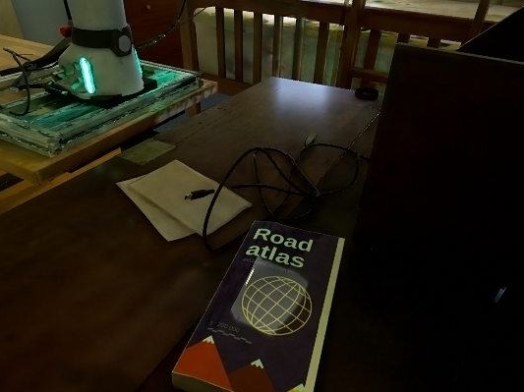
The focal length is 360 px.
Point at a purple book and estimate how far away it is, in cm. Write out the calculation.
Position in the image: (284, 288)
Edges: (209, 303), (326, 327)
Apparent span = sqrt((326 - 209)**2 + (327 - 303)**2) = 119 px
Physical span ~ 10.5 cm
Depth = focal length * physical span / apparent span = 360 * 10.5 / 119 = 31.8 cm
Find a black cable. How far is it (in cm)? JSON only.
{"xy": [312, 139], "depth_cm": 62.0}
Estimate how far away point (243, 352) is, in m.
0.281
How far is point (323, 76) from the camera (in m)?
1.482
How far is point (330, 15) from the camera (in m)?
1.315
